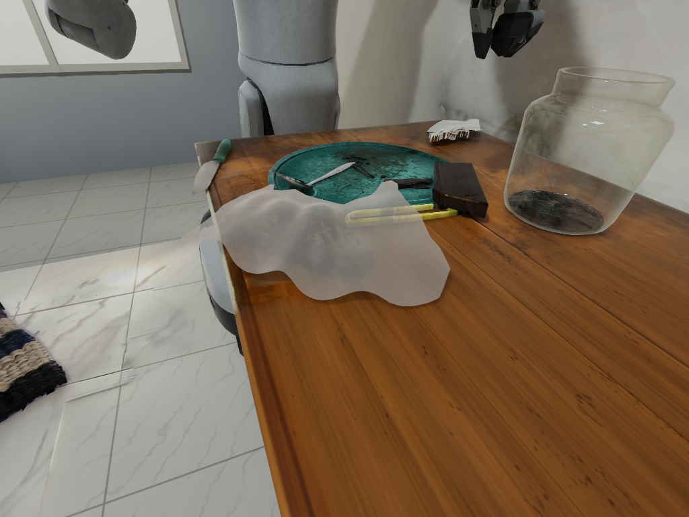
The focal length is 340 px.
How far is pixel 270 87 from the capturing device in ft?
2.409

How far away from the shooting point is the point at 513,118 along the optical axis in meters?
0.746

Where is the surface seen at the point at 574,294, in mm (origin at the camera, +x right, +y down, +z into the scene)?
(223, 35, 330)

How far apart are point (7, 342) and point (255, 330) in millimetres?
1500

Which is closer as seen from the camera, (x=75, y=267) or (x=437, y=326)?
(x=437, y=326)

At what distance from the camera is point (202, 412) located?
1.046 metres

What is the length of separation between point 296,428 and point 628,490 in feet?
0.641

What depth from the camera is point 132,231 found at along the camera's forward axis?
1.864 m

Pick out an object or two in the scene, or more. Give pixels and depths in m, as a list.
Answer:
- dark brown block (465, 191): 0.445 m
- knife (202, 183): 0.505 m
- metal spoon (295, 182): 0.441 m
- large glass jar (607, 146): 0.340 m
- stained crumpled tissue (434, 137): 0.667 m

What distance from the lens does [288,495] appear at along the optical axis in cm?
18.9

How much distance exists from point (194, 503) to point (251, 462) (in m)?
0.158

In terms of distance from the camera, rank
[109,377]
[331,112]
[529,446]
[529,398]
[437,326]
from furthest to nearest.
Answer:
[109,377] → [331,112] → [437,326] → [529,398] → [529,446]

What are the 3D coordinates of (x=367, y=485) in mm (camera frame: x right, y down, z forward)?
(13, 128, 192)

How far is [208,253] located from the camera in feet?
3.729

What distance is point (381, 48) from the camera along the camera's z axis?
1.163 m

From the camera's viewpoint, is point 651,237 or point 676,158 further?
point 676,158

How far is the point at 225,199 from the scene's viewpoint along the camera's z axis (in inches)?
18.56

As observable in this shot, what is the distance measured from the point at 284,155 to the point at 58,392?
3.662 ft
